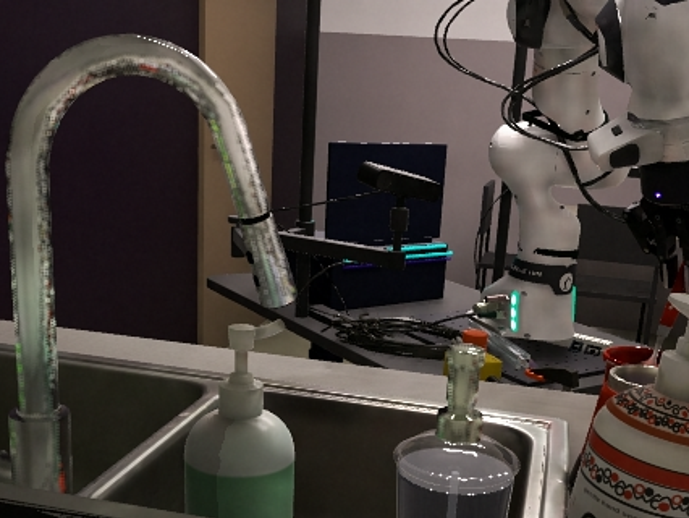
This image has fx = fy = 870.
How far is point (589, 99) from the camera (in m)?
1.455
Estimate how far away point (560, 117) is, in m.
1.469
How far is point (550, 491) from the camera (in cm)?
82.4
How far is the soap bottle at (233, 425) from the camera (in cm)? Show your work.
Actual size ≈ 6.4 cm
Endpoints: (194, 425), (284, 425)
Apparent size = 284 - 194 = 90 px
Depth = focal length * actual size / apparent size = 870 * 6.4 / 90 = 61.9 cm
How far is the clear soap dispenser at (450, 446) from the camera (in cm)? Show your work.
Actual size ≈ 7.8 cm
Endpoints: (406, 439), (517, 458)
Apparent size = sqrt((517 - 406)^2 + (458 - 439)^2) = 113 px
Depth = focal length * actual size / apparent size = 870 * 7.8 / 113 = 60.1 cm
